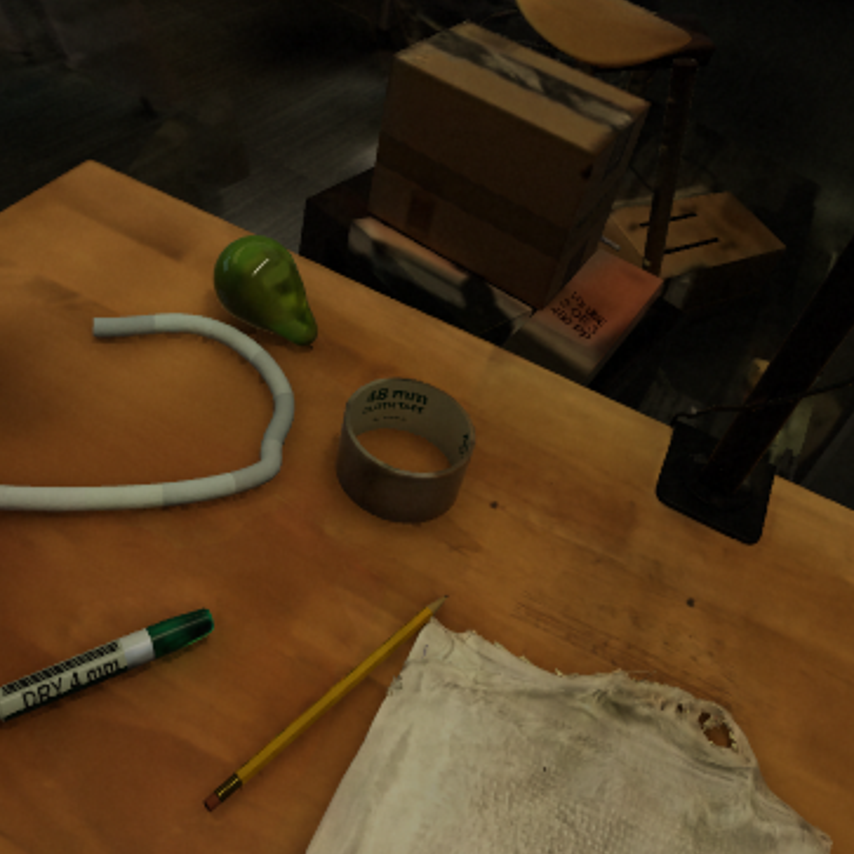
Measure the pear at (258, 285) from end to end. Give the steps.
Real size ≈ 7.4 cm
Edges: (242, 237), (274, 333)
Size in pixels = √((274 − 242)² + (333 − 237)²) = 101 px
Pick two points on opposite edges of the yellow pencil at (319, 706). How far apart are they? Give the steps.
Real size ≈ 17.3 cm
Edges: (206, 806), (446, 596)
Size in pixels = √((446 − 206)² + (806 − 596)²) = 319 px
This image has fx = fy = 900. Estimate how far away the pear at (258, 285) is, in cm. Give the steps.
Depth = focal length × real size ÷ size in pixels = 900 × 7.4 ÷ 101 = 65.9 cm
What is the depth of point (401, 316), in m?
0.733
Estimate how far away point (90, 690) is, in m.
0.467
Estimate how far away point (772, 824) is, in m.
0.459
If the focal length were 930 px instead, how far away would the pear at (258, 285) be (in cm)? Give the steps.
Depth = focal length × real size ÷ size in pixels = 930 × 7.4 ÷ 101 = 68.1 cm
